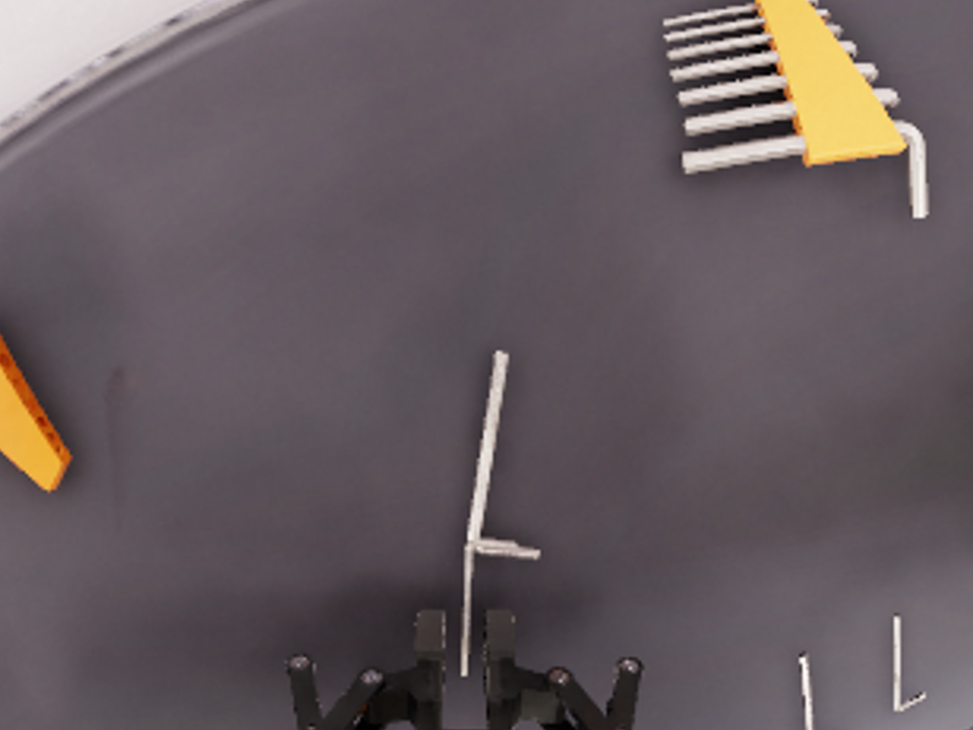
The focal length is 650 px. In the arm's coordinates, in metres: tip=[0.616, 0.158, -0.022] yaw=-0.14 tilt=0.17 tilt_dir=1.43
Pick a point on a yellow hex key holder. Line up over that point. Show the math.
Yellow hex key holder: at (835, 118)
Going straight down, the gripper lands at: (463, 598)
Offset right in the image ≈ 0.104 m
Offset up in the image ≈ 0.155 m
Image right, in the arm's axes = (cos(yaw), sin(yaw)) = (cos(-0.14), sin(-0.14)) = (0.990, -0.140)
Image up, in the arm's axes = (-sin(yaw), cos(yaw)) = (0.140, 0.990)
Move = offset right × image right + offset up × image up = 0.104 × (0.990, -0.140) + 0.155 × (0.140, 0.990) = (0.125, 0.139) m
Target = tip + move = (0.616, 0.158) + (0.125, 0.139) = (0.741, 0.297) m
Distance to move = √(0.125² + 0.139²) = 0.187 m
Lined up before the move (within 0.02 m)? 0.187 ≥ 0.02, so no
